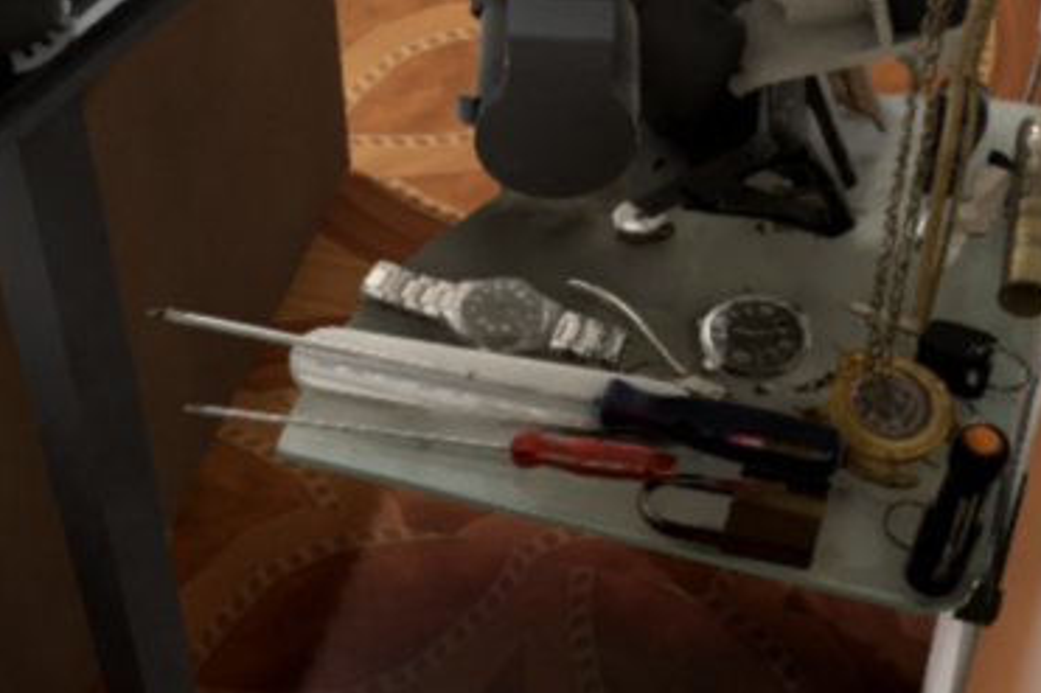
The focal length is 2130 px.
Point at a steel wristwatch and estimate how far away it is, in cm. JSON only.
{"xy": [500, 329], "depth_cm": 88.7}
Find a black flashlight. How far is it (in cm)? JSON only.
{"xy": [989, 453], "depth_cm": 74.9}
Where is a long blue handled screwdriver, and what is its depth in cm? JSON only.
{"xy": [739, 439], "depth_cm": 82.6}
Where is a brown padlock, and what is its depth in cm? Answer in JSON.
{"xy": [773, 520], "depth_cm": 82.5}
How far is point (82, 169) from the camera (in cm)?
108.2
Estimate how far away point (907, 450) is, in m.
0.839
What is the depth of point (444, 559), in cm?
174.2
